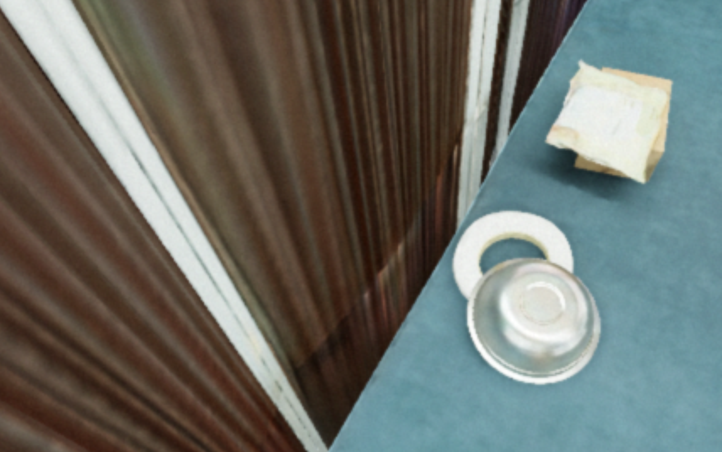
<question>Find which of the spot at pixel 690,58 and the white ring located at 468,279 lies farther from the camera.</question>
<answer>the spot at pixel 690,58</answer>
<question>Find which of the spot at pixel 95,292 and the brown cardboard box located at 657,154 lies farther from the camera.</question>
<answer>the brown cardboard box located at 657,154</answer>
<question>Find which of the silver bowl located at 530,297 and the spot at pixel 694,142 lies farther from the camera.</question>
<answer>the spot at pixel 694,142</answer>
<question>Find which of the spot at pixel 5,301 and the spot at pixel 626,154 lies farther from the camera.</question>
<answer>the spot at pixel 626,154</answer>
<question>Find which of the spot at pixel 687,34 and the spot at pixel 630,184 lies farther from the camera.</question>
<answer>the spot at pixel 687,34</answer>
<question>What's the distance between the white ring located at 468,279 and the silver bowl located at 530,297?</question>
<answer>0.079 m</answer>
<question>How much distance lies between the spot at pixel 690,58 and the brown cardboard box located at 657,154, point to point?</question>
<answer>0.238 m</answer>
